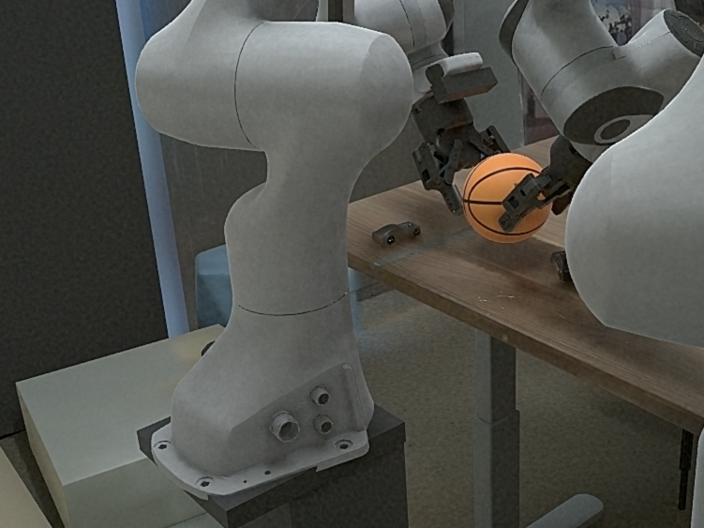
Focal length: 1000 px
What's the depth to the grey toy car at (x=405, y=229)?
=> 1.4 m
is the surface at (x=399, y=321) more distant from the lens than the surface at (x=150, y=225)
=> Yes
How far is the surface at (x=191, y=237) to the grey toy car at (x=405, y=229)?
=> 1.5 m
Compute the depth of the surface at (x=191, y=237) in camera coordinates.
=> 2.8 m
